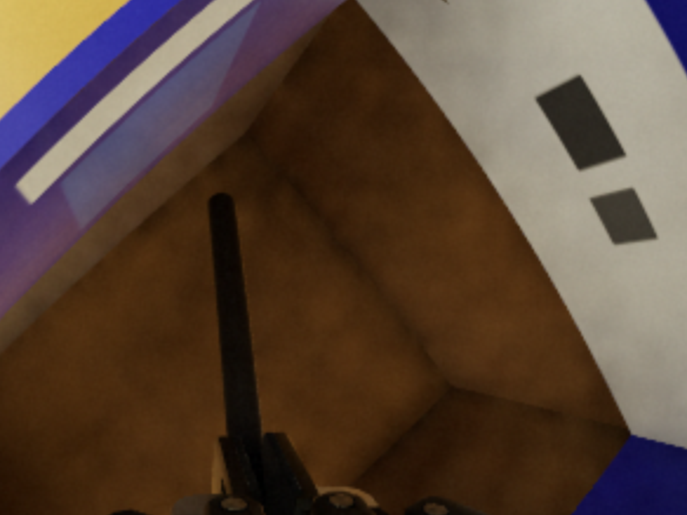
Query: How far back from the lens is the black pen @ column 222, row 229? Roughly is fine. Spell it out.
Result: Twenty-one centimetres.
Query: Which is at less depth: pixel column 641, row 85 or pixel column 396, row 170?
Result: Pixel column 641, row 85.
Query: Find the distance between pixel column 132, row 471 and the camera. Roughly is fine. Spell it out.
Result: Twenty-seven centimetres.
